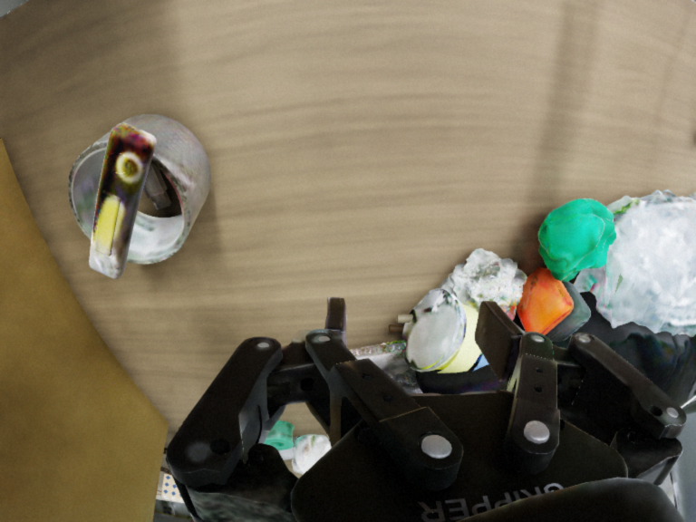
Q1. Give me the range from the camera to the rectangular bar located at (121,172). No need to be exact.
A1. Estimated at 15 centimetres.

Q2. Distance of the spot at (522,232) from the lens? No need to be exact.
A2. Its depth is about 27 centimetres.

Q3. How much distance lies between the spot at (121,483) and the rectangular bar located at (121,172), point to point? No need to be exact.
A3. It comes to 38 centimetres.

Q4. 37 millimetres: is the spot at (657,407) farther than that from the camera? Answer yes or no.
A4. Yes.

